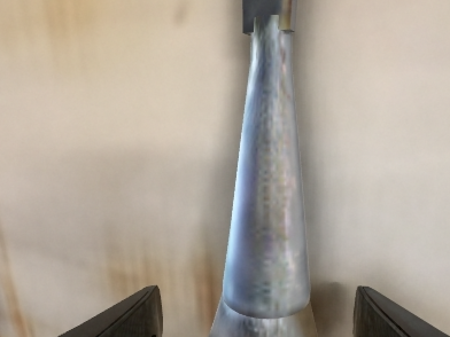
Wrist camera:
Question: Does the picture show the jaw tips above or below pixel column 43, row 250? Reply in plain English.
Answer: In the picture, the jaw tips are below pixel column 43, row 250.

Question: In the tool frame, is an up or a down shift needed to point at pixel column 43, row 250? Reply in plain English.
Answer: It's down.

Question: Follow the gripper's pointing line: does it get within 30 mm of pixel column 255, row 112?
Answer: No

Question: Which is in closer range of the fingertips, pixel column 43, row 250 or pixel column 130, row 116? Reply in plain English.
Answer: My pick is pixel column 130, row 116.

